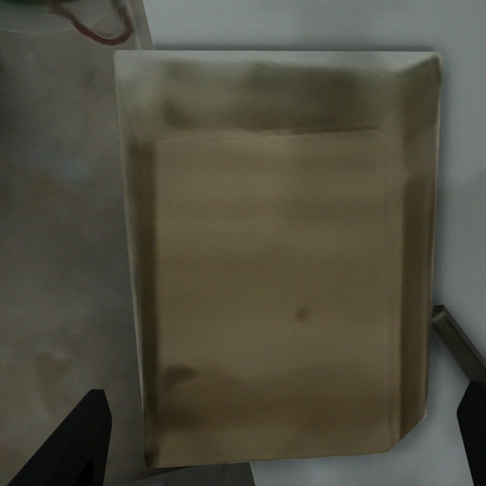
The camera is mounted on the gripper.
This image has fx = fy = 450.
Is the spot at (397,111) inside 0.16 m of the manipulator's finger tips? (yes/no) Yes.
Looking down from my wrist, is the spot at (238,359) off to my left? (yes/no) Yes.
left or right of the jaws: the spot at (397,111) Confirmed: right.
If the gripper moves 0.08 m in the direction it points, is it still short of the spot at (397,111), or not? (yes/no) No.
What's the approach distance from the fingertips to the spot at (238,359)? Around 12 mm forward.
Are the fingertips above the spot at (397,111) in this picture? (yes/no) No.
